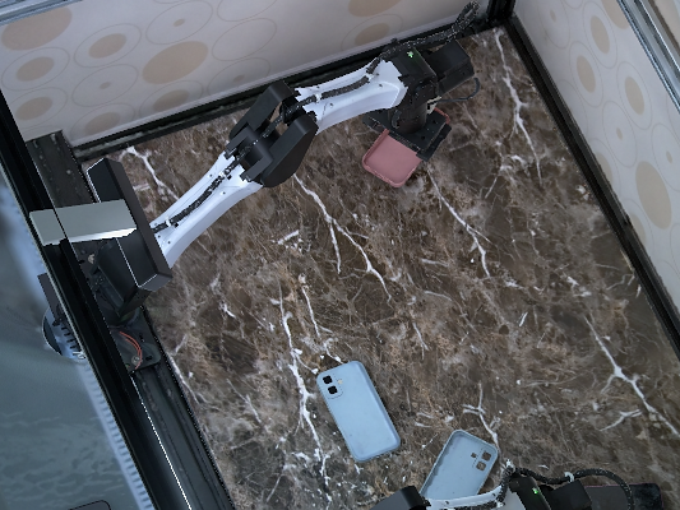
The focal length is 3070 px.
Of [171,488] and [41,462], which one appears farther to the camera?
[41,462]

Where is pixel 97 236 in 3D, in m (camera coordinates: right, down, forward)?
(-0.274, -0.021, 3.465)

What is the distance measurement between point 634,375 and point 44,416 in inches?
34.12

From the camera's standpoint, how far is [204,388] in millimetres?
4427

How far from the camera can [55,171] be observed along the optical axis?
4569mm

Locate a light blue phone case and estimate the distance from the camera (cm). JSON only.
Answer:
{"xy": [375, 425], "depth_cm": 441.6}

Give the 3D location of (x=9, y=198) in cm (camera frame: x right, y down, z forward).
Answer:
(-48.8, -8.4, 453.4)

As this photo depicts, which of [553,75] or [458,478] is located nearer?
[458,478]

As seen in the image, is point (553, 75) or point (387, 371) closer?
point (387, 371)

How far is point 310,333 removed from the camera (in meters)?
4.486

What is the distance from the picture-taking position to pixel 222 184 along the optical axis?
430.1 cm

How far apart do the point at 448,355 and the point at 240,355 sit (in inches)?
12.02

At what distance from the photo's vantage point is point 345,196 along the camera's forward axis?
4599 mm

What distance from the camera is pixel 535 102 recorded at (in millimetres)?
4711

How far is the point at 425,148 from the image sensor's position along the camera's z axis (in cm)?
453.4

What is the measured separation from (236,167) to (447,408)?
48.3 centimetres

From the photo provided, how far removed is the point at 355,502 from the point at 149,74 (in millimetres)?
721

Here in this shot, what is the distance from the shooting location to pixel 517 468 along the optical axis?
13.405 feet
